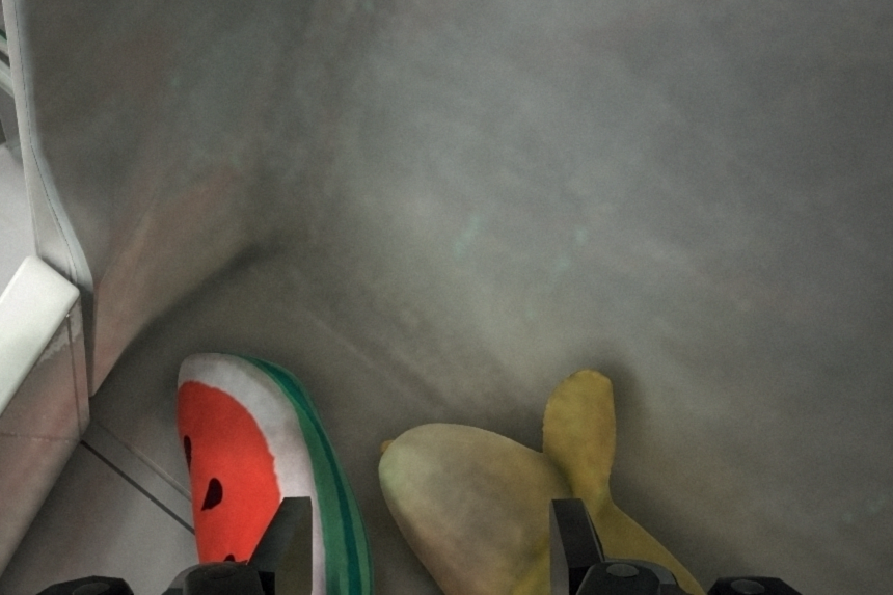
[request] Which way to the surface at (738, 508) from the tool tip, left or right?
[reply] For the surface at (738, 508), it's right.
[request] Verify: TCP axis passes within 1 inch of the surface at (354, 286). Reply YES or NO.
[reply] NO
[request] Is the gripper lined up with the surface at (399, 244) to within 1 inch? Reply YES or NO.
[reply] NO
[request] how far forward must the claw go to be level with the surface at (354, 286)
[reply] Close to 4.6 inches.
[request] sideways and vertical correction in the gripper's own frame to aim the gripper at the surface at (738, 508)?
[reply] It's 3.7 inches to the right and 0.8 inches down in the gripper's frame.
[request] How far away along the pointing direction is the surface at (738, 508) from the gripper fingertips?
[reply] That'd be 3.2 inches.
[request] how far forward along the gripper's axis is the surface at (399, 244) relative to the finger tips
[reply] About 3.6 inches.
